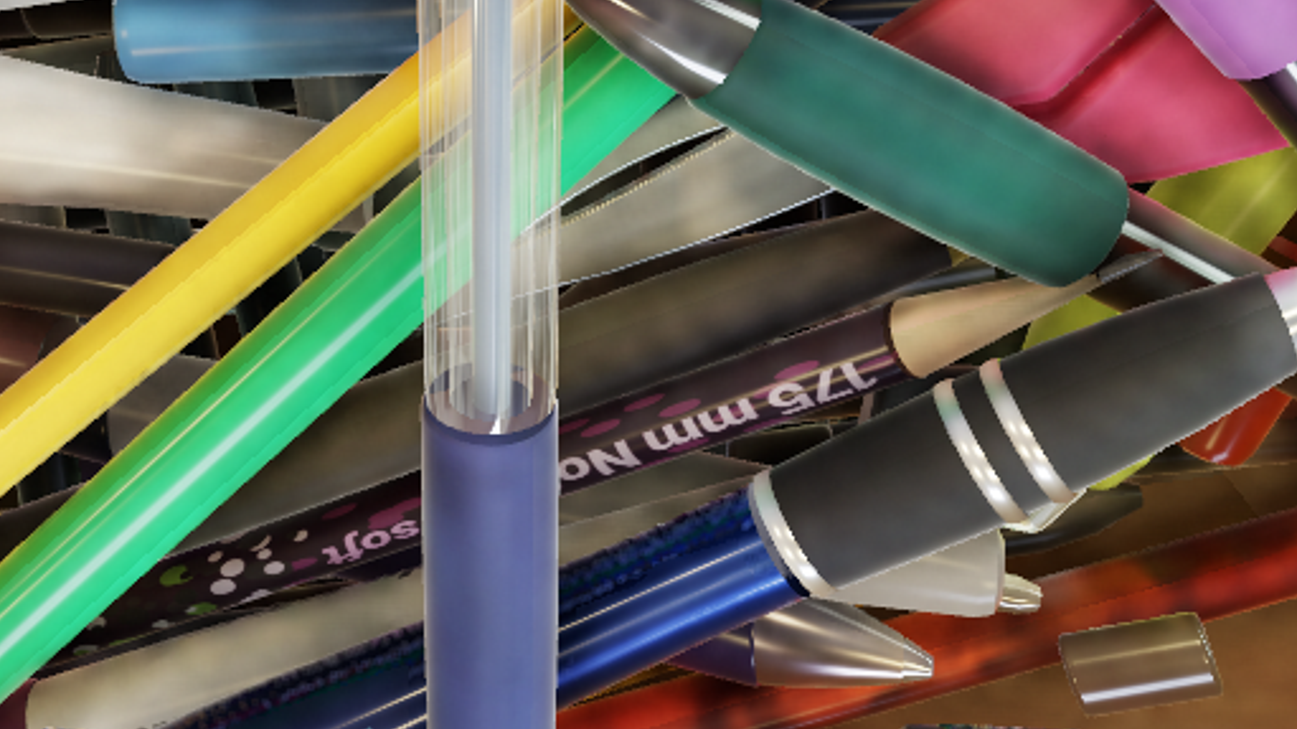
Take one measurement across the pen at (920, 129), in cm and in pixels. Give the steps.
Physical size: about 1.1 cm
Endpoints: (880, 210), (948, 74)
Size in the image = sqrt((948 - 880)^2 + (210 - 74)^2) = 152 px
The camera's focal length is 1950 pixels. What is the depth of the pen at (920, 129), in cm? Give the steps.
Depth = focal length * physical size / size in the image = 1950 * 1.1 / 152 = 14.1 cm
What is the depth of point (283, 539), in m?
0.184
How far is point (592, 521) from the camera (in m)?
0.175
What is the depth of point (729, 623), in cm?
15.9
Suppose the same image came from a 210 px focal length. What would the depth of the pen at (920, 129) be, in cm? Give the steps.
Depth = focal length * physical size / size in the image = 210 * 1.1 / 152 = 1.5 cm
